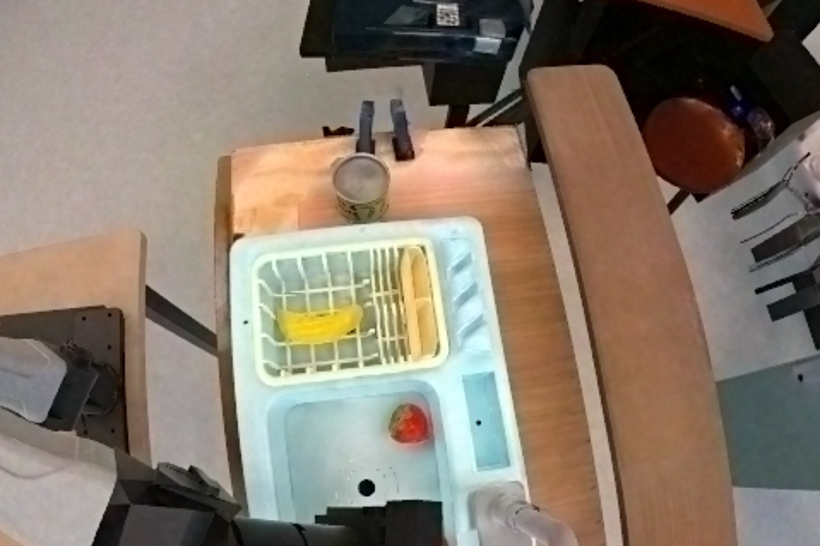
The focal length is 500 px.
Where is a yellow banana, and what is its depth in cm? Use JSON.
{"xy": [312, 332], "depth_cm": 47.8}
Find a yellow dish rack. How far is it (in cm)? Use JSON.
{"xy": [413, 261], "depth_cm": 51.0}
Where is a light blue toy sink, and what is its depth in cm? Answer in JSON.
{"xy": [302, 440], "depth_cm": 48.8}
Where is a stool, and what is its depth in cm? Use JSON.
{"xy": [695, 154], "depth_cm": 103.2}
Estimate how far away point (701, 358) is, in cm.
47.5
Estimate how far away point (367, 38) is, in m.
0.738
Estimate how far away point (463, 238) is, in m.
0.479
